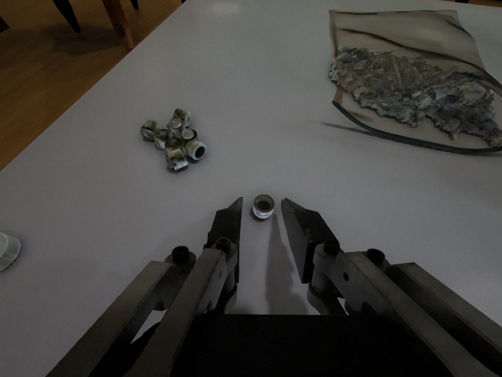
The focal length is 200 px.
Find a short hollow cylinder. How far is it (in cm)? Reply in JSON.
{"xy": [193, 149], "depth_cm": 16.4}
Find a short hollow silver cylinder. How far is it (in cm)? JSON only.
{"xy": [264, 203], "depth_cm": 14.9}
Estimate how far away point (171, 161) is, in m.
0.158
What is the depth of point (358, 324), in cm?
4.4
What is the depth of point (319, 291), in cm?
7.3
